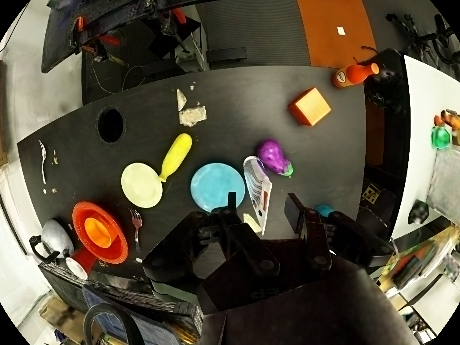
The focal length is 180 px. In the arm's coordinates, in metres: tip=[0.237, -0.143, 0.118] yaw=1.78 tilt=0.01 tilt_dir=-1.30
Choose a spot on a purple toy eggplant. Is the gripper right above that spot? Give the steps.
Purple toy eggplant: pixel (269, 157)
Going straight down, the gripper lands at: (257, 191)
Offset right in the image ≈ 0.030 m
Offset up in the image ≈ 0.017 m
Image right, in the arm's axes = (cos(yaw), sin(yaw)) = (cos(1.78), sin(1.78)) = (-0.208, 0.978)
Image up, in the arm's axes = (-sin(yaw), cos(yaw)) = (-0.978, -0.208)
Move = offset right · image right + offset up · image up = 0.030 · (-0.208, 0.978) + 0.017 · (-0.978, -0.208) = (-0.023, 0.026) m
Target = tip + move = (0.237, -0.143) + (-0.023, 0.026) = (0.214, -0.117) m
Length of the move = √((-0.023)² + 0.026²) = 0.035 m
Lined up (within 0.02 m)? 0.035 ≥ 0.02, so no
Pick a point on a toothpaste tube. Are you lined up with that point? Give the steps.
Toothpaste tube: pixel (258, 185)
Going straight down, the gripper lands at: (257, 191)
Offset right in the image ≈ 0.000 m
Offset up in the image ≈ 0.008 m
Image right, in the arm's axes = (cos(yaw), sin(yaw)) = (cos(1.78), sin(1.78)) = (-0.208, 0.978)
Image up, in the arm's axes = (-sin(yaw), cos(yaw)) = (-0.978, -0.208)
Move = offset right · image right + offset up · image up = 0.000 · (-0.208, 0.978) + 0.008 · (-0.978, -0.208) = (-0.008, -0.002) m
Target = tip + move = (0.237, -0.143) + (-0.008, -0.002) = (0.229, -0.145) m
Length of the move = √((-0.008)² + (-0.002)²) = 0.008 m
Lined up (within 0.02 m)? 0.008 < 0.02, so yes
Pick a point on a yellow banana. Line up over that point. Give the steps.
Yellow banana: pixel (169, 164)
Going straight down, the gripper lands at: (257, 191)
Offset right in the image ≈ -0.136 m
Offset up in the image ≈ 0.001 m
Image right, in the arm's axes = (cos(yaw), sin(yaw)) = (cos(1.78), sin(1.78)) = (-0.208, 0.978)
Image up, in the arm's axes = (-sin(yaw), cos(yaw)) = (-0.978, -0.208)
Move = offset right · image right + offset up · image up = -0.136 · (-0.208, 0.978) + 0.001 · (-0.978, -0.208) = (0.027, -0.133) m
Target = tip + move = (0.237, -0.143) + (0.027, -0.133) = (0.264, -0.276) m
Length of the move = √(0.027² + (-0.133)²) = 0.136 m
Already lined up (within 0.02 m)? 0.136 ≥ 0.02, so no
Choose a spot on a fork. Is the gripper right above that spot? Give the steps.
Fork: pixel (138, 222)
Going straight down, the gripper lands at: (257, 191)
Offset right in the image ≈ -0.239 m
Offset up in the image ≈ -0.143 m
Image right, in the arm's axes = (cos(yaw), sin(yaw)) = (cos(1.78), sin(1.78)) = (-0.208, 0.978)
Image up, in the arm's axes = (-sin(yaw), cos(yaw)) = (-0.978, -0.208)
Move = offset right · image right + offset up · image up = -0.239 · (-0.208, 0.978) + (-0.143) · (-0.978, -0.208) = (0.190, -0.204) m
Target = tip + move = (0.237, -0.143) + (0.190, -0.204) = (0.427, -0.347) m
Length of the move = √(0.190² + (-0.204)²) = 0.279 m
Lined up (within 0.02 m)? 0.279 ≥ 0.02, so no
